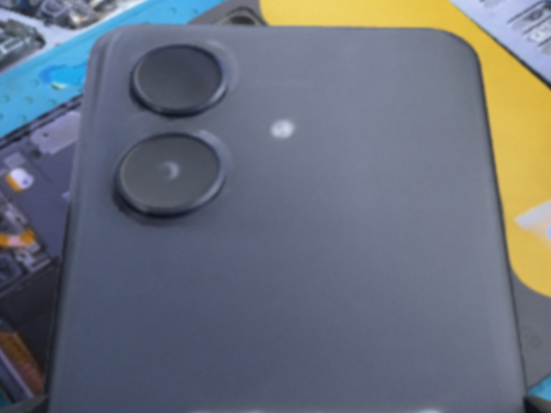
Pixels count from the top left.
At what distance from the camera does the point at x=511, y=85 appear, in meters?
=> The point at x=511, y=85 lies at roughly 0.315 m from the camera.
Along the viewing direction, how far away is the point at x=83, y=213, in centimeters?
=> The point at x=83, y=213 sits 18.8 cm from the camera.
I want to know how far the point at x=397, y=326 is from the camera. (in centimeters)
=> The range from the camera to the point at x=397, y=326 is 17.3 cm.
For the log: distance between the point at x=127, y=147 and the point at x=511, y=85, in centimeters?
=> A string stretched from the point at x=127, y=147 to the point at x=511, y=85 would measure 15.5 cm.
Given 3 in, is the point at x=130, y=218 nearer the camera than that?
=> Nope.
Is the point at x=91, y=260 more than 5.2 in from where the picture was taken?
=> Yep.
